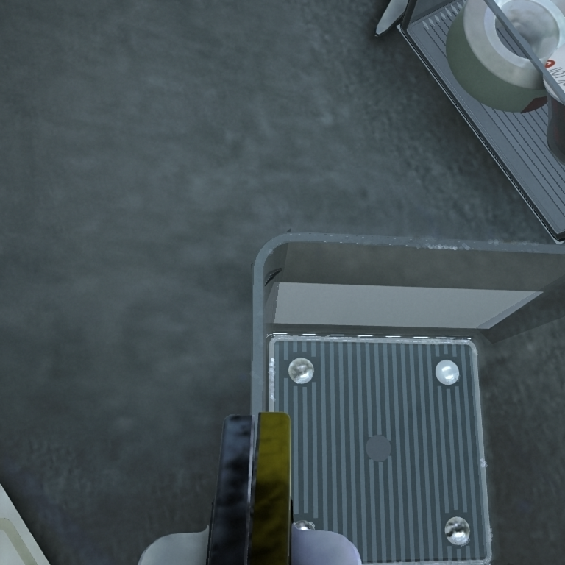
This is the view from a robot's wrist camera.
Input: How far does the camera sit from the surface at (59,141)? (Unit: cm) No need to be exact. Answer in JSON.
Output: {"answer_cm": 24}
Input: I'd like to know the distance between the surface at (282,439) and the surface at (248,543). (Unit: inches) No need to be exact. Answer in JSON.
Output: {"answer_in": 1}
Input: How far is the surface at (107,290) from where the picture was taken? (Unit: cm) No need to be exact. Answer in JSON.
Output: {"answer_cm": 23}
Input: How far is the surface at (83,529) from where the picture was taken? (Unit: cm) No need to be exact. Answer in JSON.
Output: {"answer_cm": 21}
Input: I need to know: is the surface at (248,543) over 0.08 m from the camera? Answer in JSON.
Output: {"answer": true}
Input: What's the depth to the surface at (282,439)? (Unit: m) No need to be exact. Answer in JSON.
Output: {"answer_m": 0.13}
